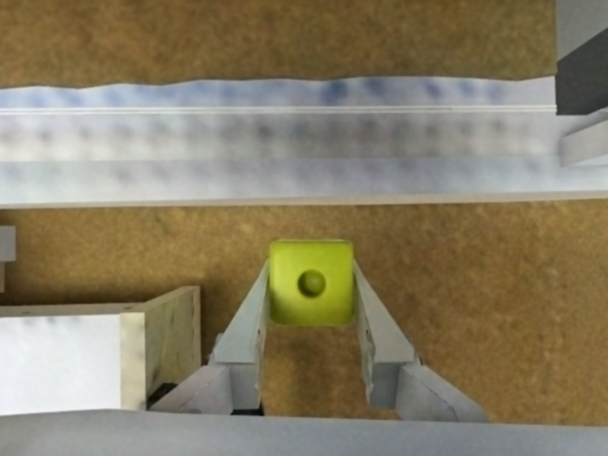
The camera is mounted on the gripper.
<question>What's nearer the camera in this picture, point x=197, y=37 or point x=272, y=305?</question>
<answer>From the camera's viewpoint, the closer of point x=197, y=37 and point x=272, y=305 is point x=272, y=305.</answer>
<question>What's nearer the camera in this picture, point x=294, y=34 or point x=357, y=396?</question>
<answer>From the camera's viewpoint, the closer of point x=294, y=34 and point x=357, y=396 is point x=294, y=34.</answer>
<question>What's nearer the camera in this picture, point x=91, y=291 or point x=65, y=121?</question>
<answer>From the camera's viewpoint, the closer of point x=91, y=291 and point x=65, y=121 is point x=65, y=121.</answer>
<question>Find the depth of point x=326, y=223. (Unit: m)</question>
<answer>From the lens, point x=326, y=223 is about 0.448 metres away.</answer>
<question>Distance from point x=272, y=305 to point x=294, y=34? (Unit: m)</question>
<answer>A straight line from point x=294, y=34 to point x=272, y=305 would be 0.140 metres long.</answer>
